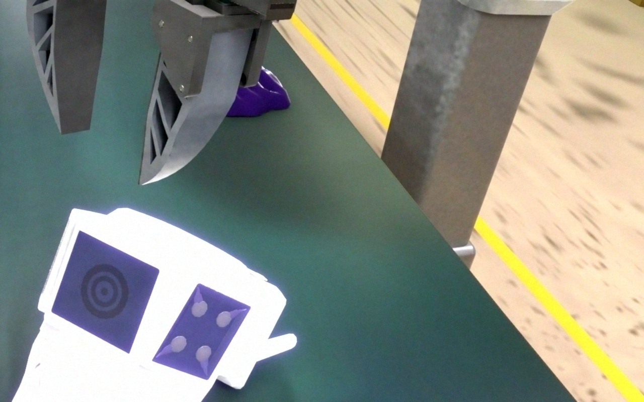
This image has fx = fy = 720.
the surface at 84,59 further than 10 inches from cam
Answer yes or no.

yes

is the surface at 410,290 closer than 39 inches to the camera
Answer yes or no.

yes

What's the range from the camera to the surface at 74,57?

approximately 12.9 inches

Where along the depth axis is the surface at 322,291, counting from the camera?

approximately 22.5 inches

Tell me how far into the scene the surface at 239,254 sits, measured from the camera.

approximately 23.3 inches

